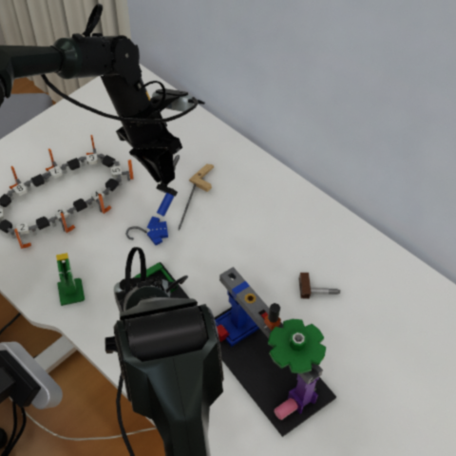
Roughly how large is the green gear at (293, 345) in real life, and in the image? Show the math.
True size ≈ 8.1 cm
Edge pixels: (270, 345), (324, 345)
Size in pixels = 324 - 270 = 54 px
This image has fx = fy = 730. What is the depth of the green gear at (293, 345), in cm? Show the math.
Distance from the camera = focal length × true size / size in pixels = 730 × 8.1 / 54 = 109.5 cm
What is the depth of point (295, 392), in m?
1.182
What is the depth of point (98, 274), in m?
1.360
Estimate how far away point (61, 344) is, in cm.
204.2
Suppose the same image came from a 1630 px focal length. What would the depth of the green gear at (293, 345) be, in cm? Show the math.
Distance from the camera = focal length × true size / size in pixels = 1630 × 8.1 / 54 = 244.5 cm
